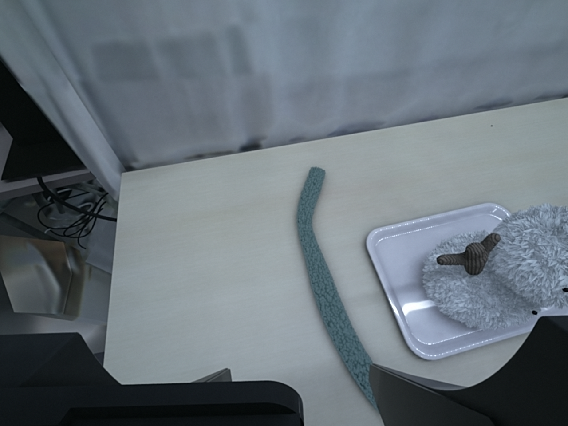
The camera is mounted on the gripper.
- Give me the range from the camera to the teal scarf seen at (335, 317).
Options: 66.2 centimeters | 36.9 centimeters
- 36.9 centimeters
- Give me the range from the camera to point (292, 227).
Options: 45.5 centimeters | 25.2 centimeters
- 45.5 centimeters
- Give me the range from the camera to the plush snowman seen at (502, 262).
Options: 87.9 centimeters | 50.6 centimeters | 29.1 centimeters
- 29.1 centimeters
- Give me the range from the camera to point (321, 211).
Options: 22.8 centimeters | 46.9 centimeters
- 46.9 centimeters
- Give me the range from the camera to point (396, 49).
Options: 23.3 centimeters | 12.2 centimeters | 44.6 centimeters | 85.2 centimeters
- 44.6 centimeters
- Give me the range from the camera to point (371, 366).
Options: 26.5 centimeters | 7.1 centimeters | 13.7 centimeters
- 13.7 centimeters
